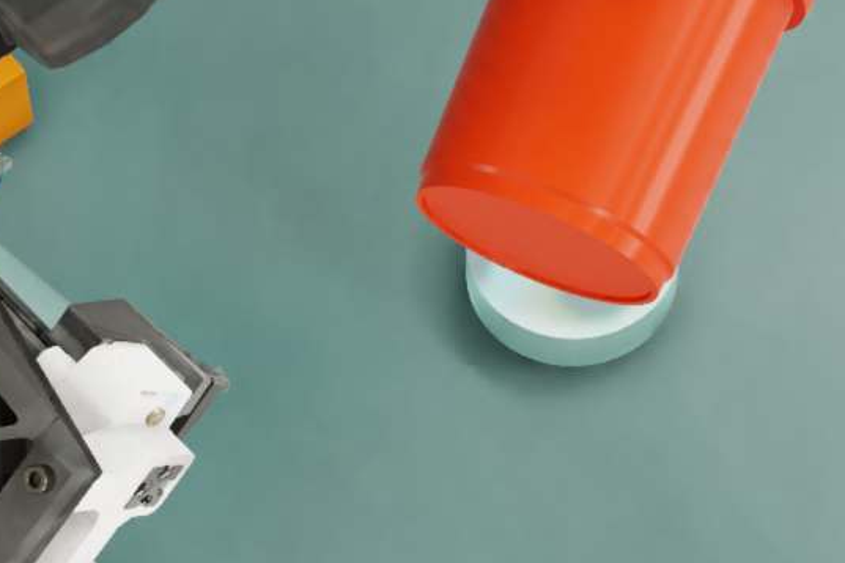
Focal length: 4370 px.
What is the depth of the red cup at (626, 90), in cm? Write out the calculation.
Actual size ≈ 5.4 cm
Edges: (472, 38), (739, 129)
Apparent size = √((739 - 472)² + (129 - 38)²) = 282 px
Distance = focal length × actual size / apparent size = 4370 × 5.4 / 282 = 83.7 cm
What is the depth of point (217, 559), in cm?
103.2
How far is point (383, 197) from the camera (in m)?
1.086
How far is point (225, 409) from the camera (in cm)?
105.3
